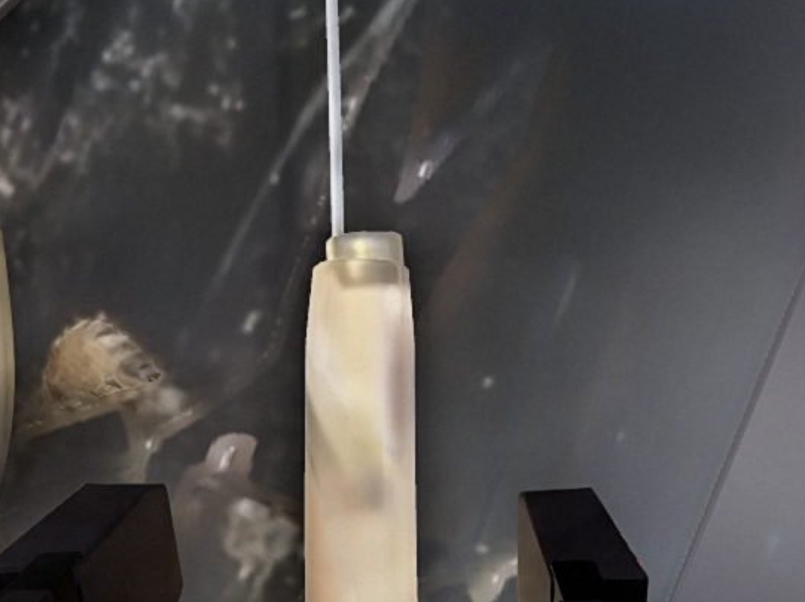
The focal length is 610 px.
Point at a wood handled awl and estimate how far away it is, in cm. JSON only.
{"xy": [377, 599], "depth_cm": 10.2}
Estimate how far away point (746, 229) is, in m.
0.125
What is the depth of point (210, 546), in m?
0.121
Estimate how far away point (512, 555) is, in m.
0.123
